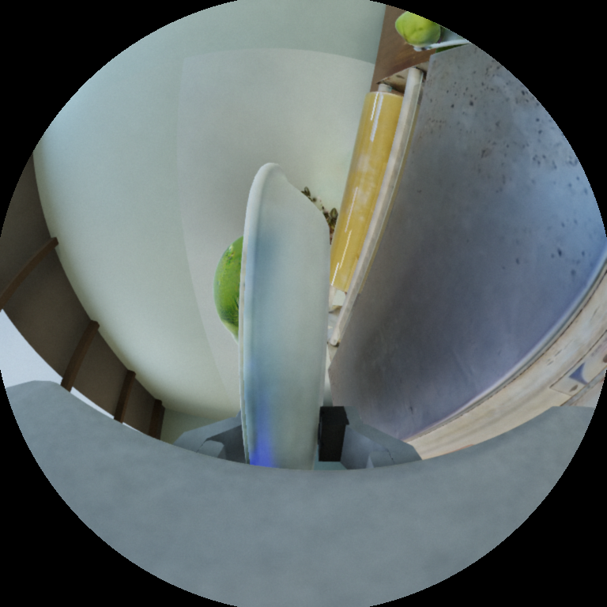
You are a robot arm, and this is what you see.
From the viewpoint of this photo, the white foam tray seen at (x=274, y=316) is 0.050 meters away.
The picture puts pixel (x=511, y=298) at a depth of 0.073 meters.
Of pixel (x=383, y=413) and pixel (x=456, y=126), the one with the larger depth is pixel (x=383, y=413).
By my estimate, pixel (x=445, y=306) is 0.126 meters from the camera.
